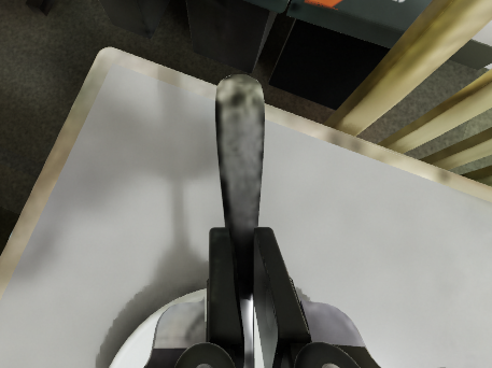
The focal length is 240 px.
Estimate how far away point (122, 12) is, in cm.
86.5
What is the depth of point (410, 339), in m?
0.132
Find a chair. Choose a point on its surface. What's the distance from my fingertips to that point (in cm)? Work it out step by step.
Where the fingertips would meet: pixel (240, 246), depth ≈ 8.6 cm
Chair: pixel (391, 80), depth ≈ 18.8 cm
Ahead = object depth − fingertip depth = 18.8 − 8.6 = 10.2 cm
Right of the fingertips ≈ 13.0 cm
Down from the fingertips ≈ -10.0 cm
Straight-line distance = √(ahead² + right² + down²) = √(10.2² + 13.0² + (-10.0)²) = 19.3 cm
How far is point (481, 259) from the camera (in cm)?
13.7
